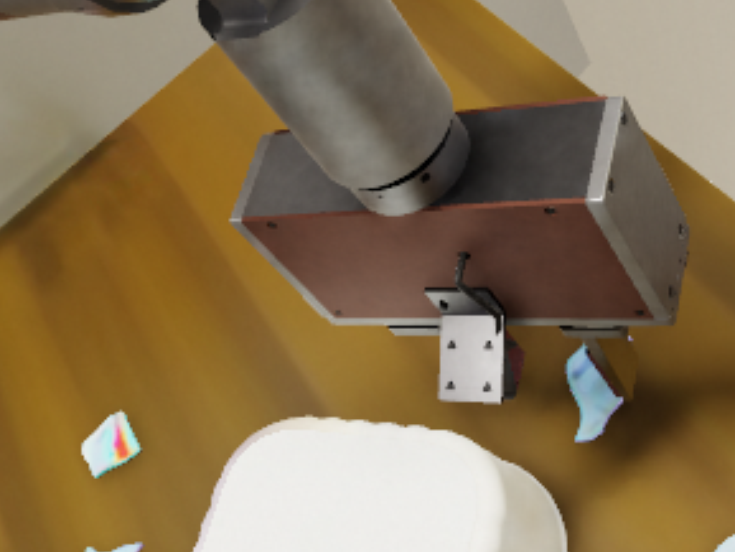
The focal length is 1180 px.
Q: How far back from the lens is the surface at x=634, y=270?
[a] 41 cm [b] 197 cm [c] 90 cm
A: [a]
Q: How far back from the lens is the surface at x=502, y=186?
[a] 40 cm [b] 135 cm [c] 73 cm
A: [a]
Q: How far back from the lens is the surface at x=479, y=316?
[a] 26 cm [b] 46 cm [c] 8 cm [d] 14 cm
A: [b]
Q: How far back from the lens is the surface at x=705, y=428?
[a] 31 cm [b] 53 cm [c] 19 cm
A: [b]
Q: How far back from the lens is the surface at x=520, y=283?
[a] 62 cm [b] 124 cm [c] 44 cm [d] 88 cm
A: [c]
